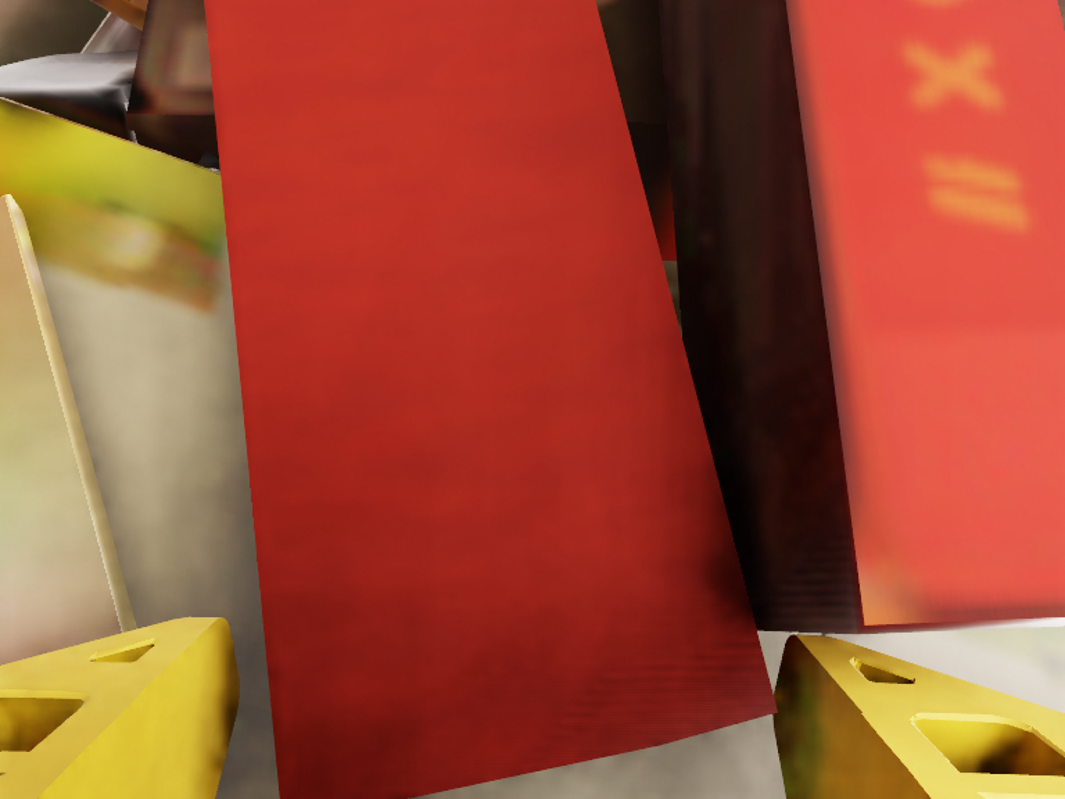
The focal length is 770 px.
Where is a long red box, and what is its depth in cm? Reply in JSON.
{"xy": [551, 423], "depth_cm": 8.9}
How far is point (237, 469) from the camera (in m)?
0.115
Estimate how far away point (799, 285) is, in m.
0.075
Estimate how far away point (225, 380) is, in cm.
11.9
